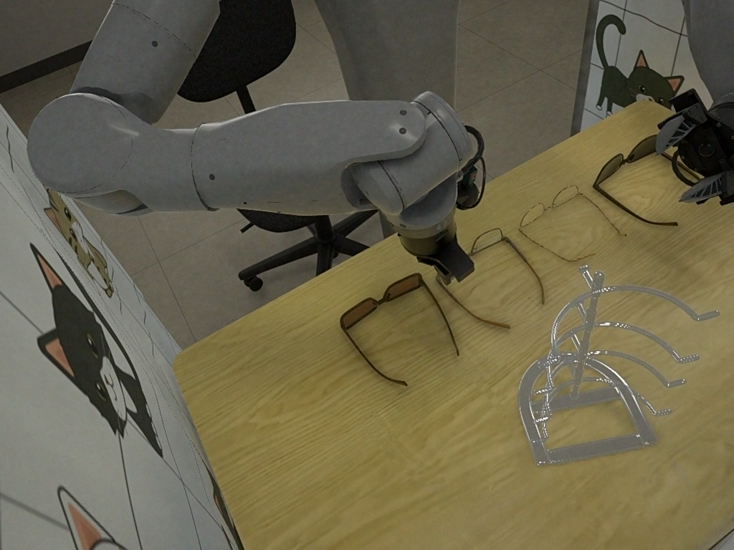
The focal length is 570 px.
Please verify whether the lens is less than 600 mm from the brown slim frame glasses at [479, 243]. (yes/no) No
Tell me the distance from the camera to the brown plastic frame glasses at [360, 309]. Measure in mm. 835 mm
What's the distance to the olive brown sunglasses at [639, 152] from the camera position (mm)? 966 mm
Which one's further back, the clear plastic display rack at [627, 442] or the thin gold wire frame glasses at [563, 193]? The thin gold wire frame glasses
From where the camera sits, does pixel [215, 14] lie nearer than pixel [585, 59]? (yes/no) Yes
